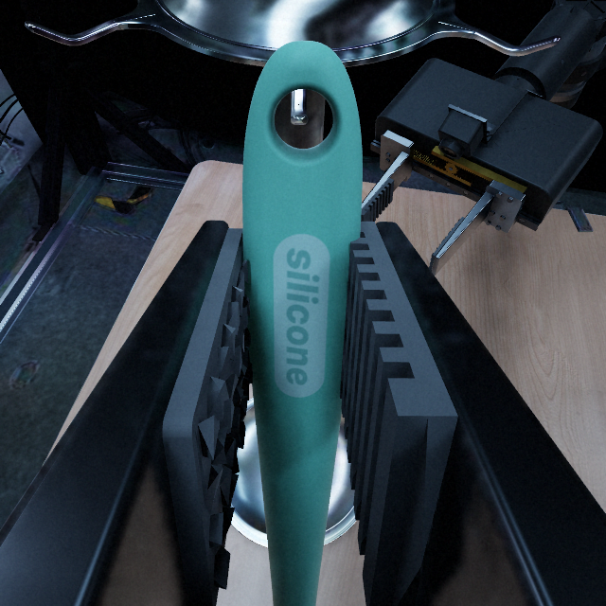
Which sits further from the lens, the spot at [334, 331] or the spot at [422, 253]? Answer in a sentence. From the camera's viewpoint, the farther of the spot at [422, 253] and the spot at [334, 331] is the spot at [422, 253].
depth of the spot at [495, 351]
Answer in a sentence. The camera's distance to the spot at [495, 351] comes out to 0.52 m.
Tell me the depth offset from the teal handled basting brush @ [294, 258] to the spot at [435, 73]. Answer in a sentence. The camera's distance to the spot at [435, 73] is greater than its distance to the teal handled basting brush @ [294, 258] by 0.32 m.
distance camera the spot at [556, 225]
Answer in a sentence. The range from the camera to the spot at [556, 225] is 0.63 m.
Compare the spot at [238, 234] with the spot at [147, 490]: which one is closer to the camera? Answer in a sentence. Looking at the spot at [238, 234] and the spot at [147, 490], the camera sits closer to the spot at [147, 490].
